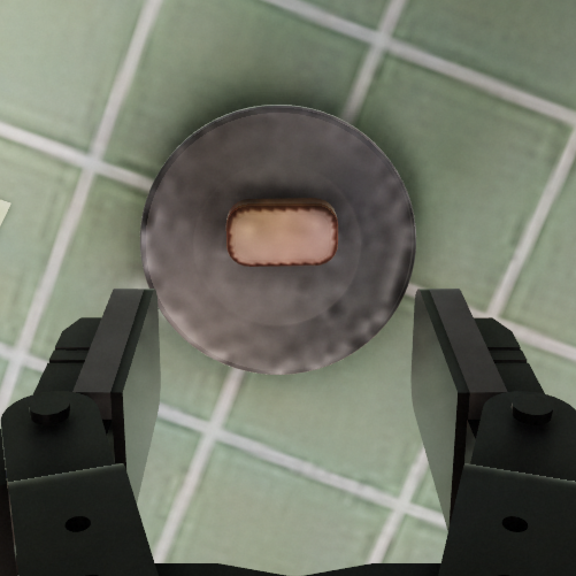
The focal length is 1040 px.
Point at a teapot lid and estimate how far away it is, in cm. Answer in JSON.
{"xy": [225, 261], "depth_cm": 22.5}
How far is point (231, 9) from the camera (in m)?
0.229
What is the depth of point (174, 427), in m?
0.248
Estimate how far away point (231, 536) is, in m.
0.254
